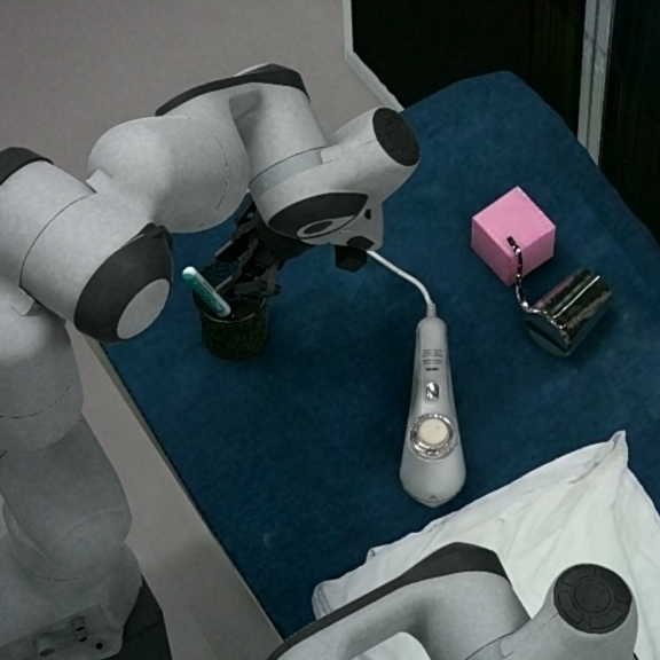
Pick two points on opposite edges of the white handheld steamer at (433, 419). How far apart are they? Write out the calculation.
True size: about 24.1 cm
Edges: (433, 303), (433, 507)
Size in the image = 507 - 303 = 204 px
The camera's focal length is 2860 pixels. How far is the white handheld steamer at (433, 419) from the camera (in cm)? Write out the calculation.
Depth = focal length * true size / size in the image = 2860 * 24.1 / 204 = 337.9 cm
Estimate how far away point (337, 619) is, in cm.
247.1
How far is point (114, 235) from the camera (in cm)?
257.5
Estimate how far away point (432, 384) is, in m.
3.189
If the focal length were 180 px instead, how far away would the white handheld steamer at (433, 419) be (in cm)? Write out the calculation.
Depth = focal length * true size / size in the image = 180 * 24.1 / 204 = 21.3 cm
